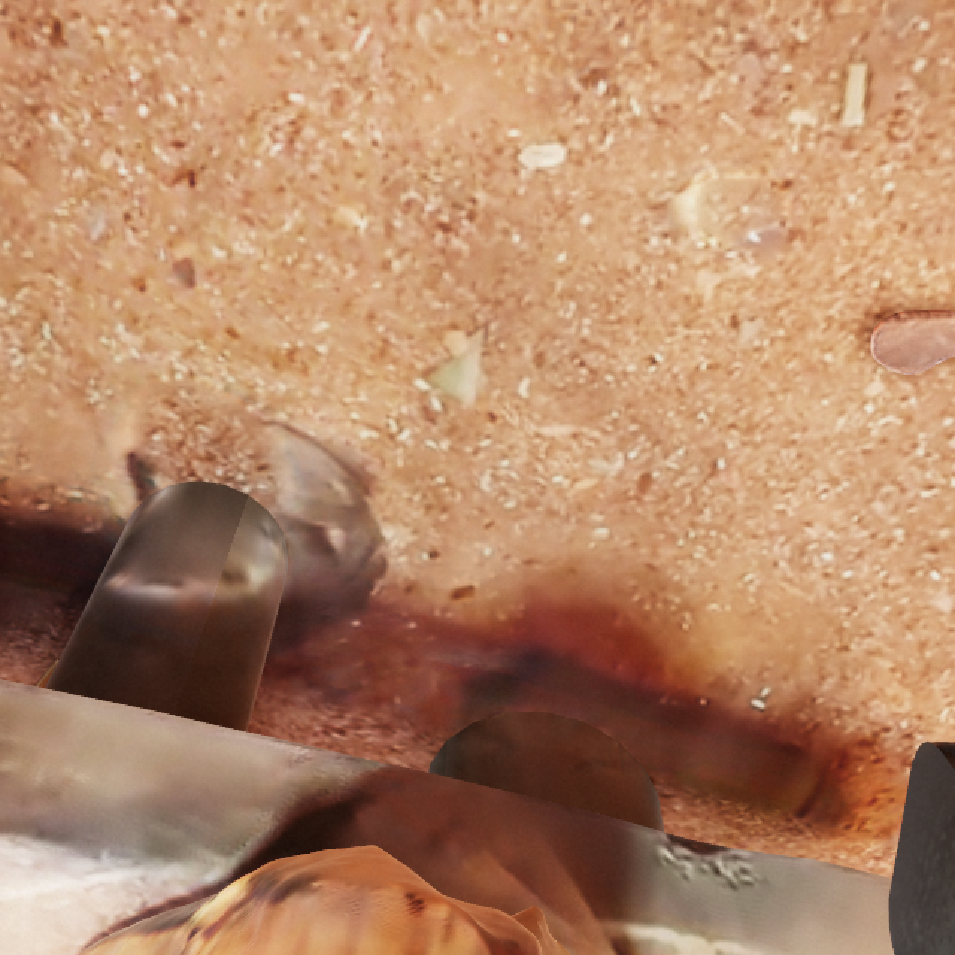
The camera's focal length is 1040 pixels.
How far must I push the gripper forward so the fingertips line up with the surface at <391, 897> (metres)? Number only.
0.121
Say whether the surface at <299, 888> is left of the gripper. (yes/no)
yes
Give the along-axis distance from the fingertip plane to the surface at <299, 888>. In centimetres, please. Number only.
13.1
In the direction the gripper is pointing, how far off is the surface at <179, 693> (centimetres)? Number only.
32.9
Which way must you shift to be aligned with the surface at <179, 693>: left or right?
left
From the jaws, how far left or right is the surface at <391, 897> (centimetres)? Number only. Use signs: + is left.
1.4
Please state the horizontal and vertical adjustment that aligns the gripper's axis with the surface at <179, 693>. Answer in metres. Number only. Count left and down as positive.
(0.129, 0.200)
